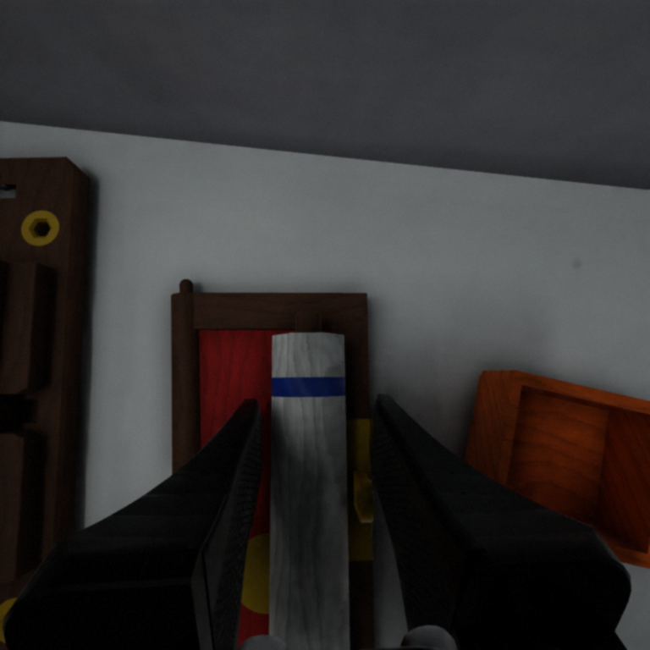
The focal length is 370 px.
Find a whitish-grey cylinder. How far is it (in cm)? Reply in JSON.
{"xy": [296, 572], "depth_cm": 10.7}
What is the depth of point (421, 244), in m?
0.155
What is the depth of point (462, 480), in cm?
7.5
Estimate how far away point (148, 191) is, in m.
0.155
